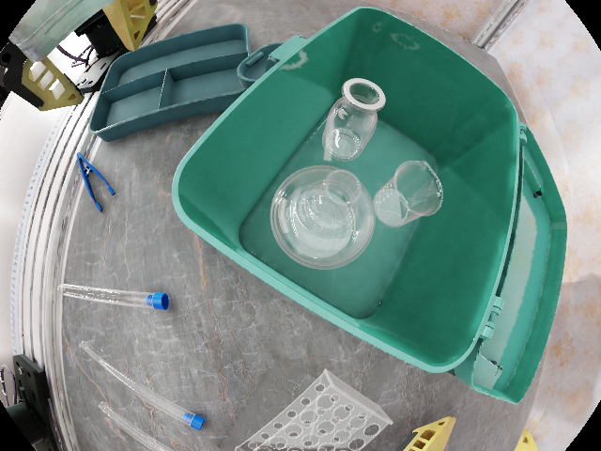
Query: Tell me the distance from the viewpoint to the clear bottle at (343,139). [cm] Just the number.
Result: 19.2
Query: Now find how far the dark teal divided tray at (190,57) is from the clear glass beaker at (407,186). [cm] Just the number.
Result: 32.7
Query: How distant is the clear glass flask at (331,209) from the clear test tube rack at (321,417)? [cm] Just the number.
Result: 16.3
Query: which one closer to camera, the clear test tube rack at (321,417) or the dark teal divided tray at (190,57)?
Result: clear test tube rack
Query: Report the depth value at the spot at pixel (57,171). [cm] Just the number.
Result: 20.4
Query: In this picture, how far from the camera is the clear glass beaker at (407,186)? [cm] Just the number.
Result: 21.2
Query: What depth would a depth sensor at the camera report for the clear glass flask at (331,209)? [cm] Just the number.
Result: 13.2
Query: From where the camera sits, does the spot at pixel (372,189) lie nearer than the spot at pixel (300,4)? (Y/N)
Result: Y
